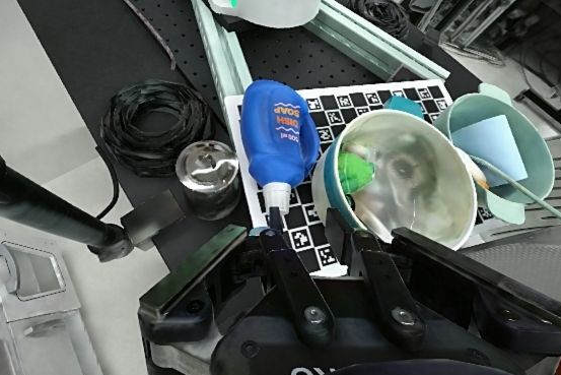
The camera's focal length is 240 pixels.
- Before grasping the spot at (326, 241), what lateral and vertical alignment move is needed (millimeters)?
- Slide 30 millimetres right and 40 millimetres down.
- Before grasping the lidded cylindrical container @ (193, 169), what lateral and vertical alignment move is needed (millimeters)?
- Slide 90 millimetres left and 27 millimetres up.
- Before grasping the blue bottle @ (265, 120), what lateral and vertical alignment move is needed (millimeters)?
- Slide 27 millimetres left and 68 millimetres up.
- Before grasping the spot at (355, 75), what lateral and vertical alignment move is needed (millimeters)?
- Slide 116 millimetres right and 132 millimetres up.
- Am I, at my fingertips, closer than 350 millimetres to the light green spoon @ (553, 210)? Reply YES or NO.
- YES
